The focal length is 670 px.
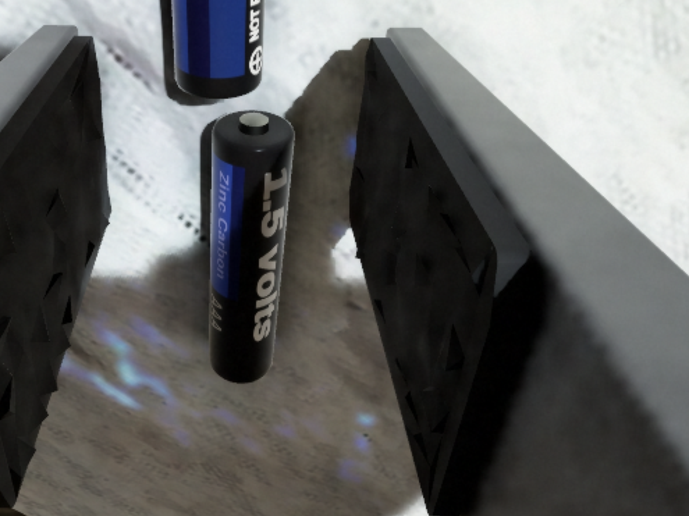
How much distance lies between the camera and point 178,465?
131mm

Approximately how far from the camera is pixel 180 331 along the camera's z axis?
0.354 ft

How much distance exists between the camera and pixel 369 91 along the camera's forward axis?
0.074 m

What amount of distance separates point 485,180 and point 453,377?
0.52 inches

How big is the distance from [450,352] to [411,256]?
0.043 feet

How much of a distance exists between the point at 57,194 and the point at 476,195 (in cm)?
3.5

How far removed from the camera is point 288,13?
78 mm

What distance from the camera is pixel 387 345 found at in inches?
2.54

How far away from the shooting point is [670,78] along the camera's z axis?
0.091 m

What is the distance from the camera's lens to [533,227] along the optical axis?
0.041m

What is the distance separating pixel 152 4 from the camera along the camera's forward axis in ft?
0.242

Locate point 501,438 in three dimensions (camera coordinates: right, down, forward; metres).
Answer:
(0.009, 0.011, 0.045)

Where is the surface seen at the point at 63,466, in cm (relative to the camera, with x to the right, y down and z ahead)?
(-5.7, 4.2, 12.9)

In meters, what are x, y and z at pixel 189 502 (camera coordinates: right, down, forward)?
(-0.033, 0.051, 0.140)

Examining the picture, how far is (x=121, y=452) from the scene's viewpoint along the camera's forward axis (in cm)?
12.7

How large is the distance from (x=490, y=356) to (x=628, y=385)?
1.1cm
